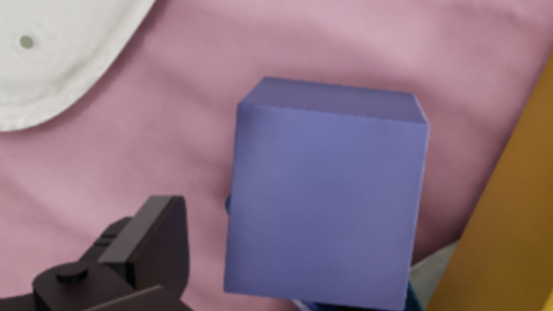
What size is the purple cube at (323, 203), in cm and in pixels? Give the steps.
Physical span ≈ 8.9 cm
Edges: (313, 302), (336, 84)
Apparent span = √((336 − 313)² + (302 − 84)²) = 219 px
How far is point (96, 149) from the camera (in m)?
0.314
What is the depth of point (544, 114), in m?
0.279
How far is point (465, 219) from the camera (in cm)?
32.3
